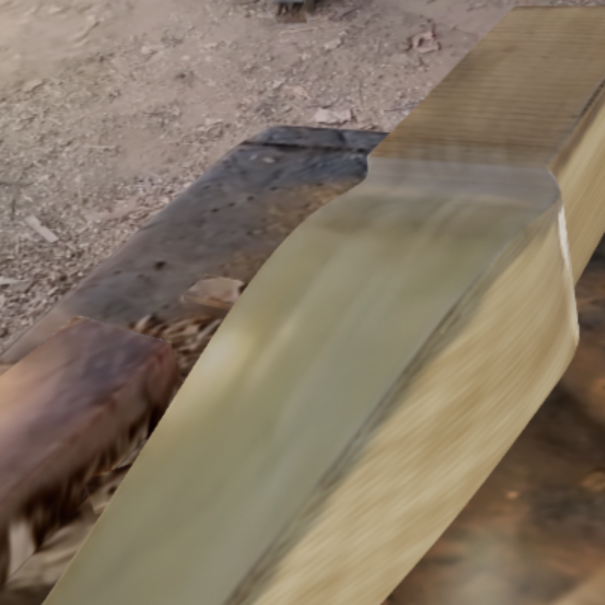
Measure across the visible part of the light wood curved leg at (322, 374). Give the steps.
Actual size ~ 6.7 cm
Edges: (231, 308), (477, 488)
Apparent size = sqrt((477 - 231)**2 + (488 - 308)**2) = 305 px
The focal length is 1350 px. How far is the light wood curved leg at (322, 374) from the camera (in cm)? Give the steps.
Depth = focal length * actual size / apparent size = 1350 * 6.7 / 305 = 29.7 cm
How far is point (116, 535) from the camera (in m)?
0.278
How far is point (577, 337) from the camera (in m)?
0.344
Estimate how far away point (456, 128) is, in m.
0.403
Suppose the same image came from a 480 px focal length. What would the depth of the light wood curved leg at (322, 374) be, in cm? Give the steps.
Depth = focal length * actual size / apparent size = 480 * 6.7 / 305 = 10.5 cm
